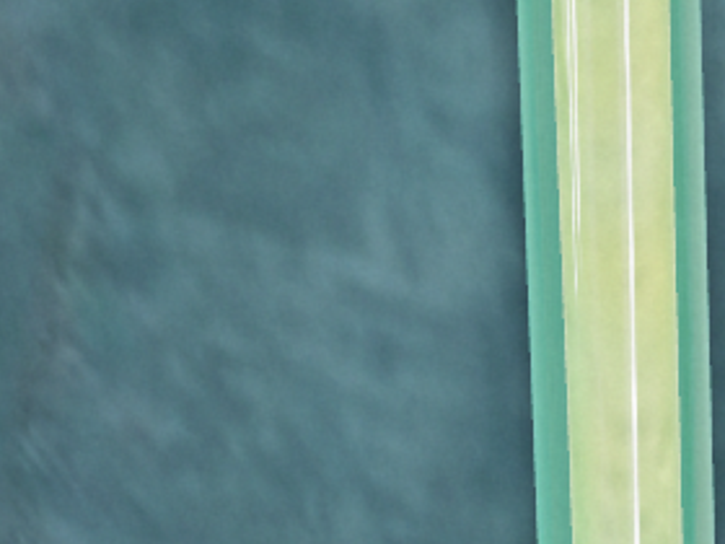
Question: Does the surface at (216, 452) fall at a range of less than 5 inches from the camera?
Answer: No

Question: How far does the surface at (226, 483) sit from the surface at (110, 234)?
Answer: roughly 1.8 inches

Question: how far away is the surface at (444, 291) from the camera in this shot
Answer: It's about 8.6 inches away.

Question: Let me know the depth of the surface at (110, 234).
Answer: Around 8.9 inches.

Question: Estimate the real-world distance between the surface at (444, 291) and the surface at (267, 444).
Answer: Close to 1.6 inches.

Question: Range to the surface at (58, 275)?
Answer: That's 9.0 inches.

